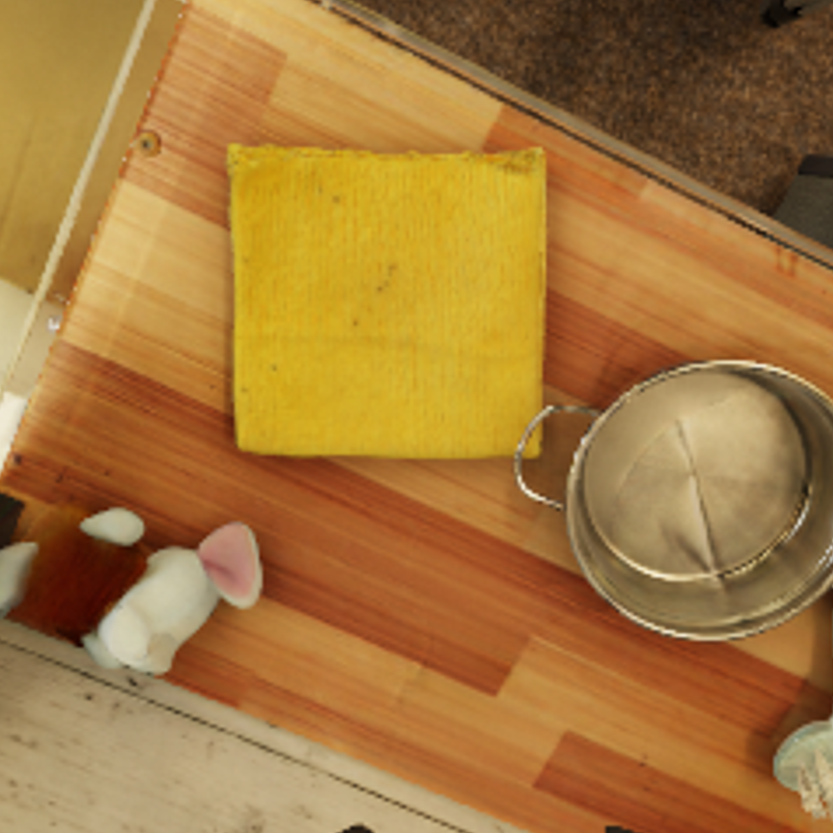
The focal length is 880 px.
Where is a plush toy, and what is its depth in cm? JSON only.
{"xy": [138, 621], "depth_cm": 29.1}
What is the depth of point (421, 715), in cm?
33.6
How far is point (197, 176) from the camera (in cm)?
28.8
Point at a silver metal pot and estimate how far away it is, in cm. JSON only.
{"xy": [750, 498], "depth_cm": 31.4}
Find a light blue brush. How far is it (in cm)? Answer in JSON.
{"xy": [820, 757], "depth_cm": 31.6}
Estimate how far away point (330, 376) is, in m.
0.293
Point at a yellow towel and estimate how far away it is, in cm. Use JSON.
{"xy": [327, 323], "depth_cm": 28.8}
